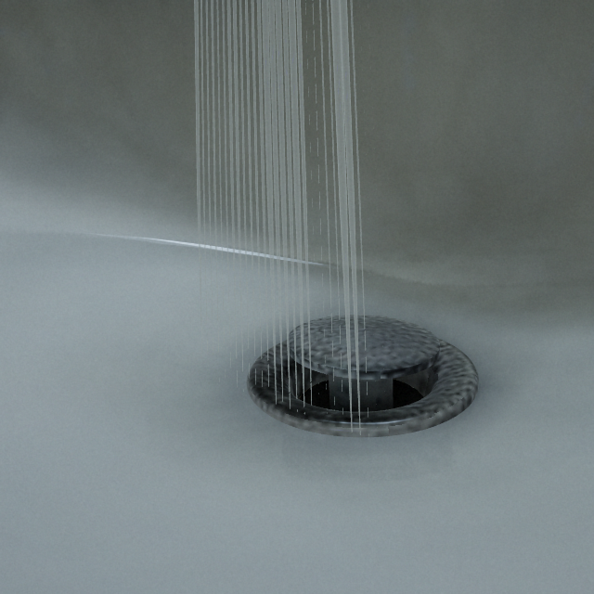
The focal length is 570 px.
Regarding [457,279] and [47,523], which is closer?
[47,523]

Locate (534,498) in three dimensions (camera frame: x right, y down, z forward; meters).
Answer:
(0.035, 0.029, 0.084)

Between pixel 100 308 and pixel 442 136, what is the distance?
0.123 metres

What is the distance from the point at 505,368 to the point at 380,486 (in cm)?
6.2

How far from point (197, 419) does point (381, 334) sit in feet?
0.159

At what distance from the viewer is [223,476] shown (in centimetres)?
9.6

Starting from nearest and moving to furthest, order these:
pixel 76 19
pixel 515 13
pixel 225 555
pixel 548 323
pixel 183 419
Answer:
1. pixel 225 555
2. pixel 183 419
3. pixel 548 323
4. pixel 515 13
5. pixel 76 19

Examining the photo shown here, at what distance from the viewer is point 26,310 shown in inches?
6.60

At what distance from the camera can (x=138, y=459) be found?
10.2 cm

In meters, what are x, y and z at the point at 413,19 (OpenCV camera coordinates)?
(0.039, -0.092, 0.191)

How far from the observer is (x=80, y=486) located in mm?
95

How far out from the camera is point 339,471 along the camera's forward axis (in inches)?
3.92

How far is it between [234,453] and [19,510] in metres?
0.036

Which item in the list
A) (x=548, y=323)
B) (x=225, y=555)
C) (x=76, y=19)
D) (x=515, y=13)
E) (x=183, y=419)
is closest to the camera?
(x=225, y=555)

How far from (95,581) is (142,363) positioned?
0.074 metres

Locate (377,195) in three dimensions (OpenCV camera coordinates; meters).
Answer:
(0.028, -0.036, 0.201)

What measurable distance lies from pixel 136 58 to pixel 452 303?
5.96 inches

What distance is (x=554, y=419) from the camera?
0.109 metres

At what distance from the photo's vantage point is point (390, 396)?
0.141 m

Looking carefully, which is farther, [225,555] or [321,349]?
[321,349]

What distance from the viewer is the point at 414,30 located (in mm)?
191

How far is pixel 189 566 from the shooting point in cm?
7.5

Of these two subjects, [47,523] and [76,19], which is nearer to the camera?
[47,523]
